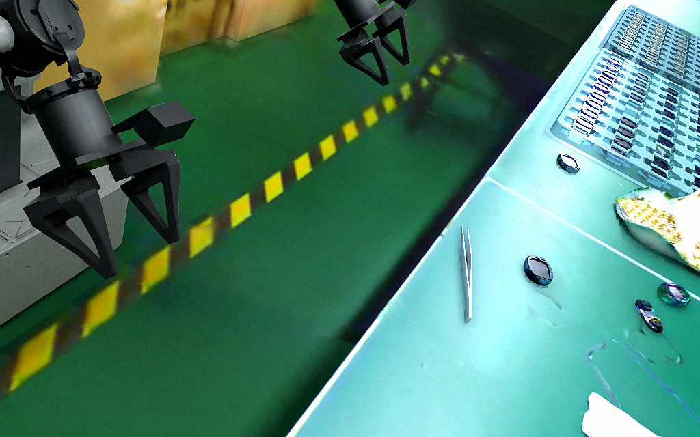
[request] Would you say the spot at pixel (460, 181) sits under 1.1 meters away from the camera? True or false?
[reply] False
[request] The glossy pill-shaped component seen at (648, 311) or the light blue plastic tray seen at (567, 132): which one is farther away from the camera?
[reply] The light blue plastic tray sits farther back.
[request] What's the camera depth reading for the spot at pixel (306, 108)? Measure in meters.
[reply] Estimated at 2.31 meters.
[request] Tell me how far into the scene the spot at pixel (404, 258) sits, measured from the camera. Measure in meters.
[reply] Maybe 1.83 meters.
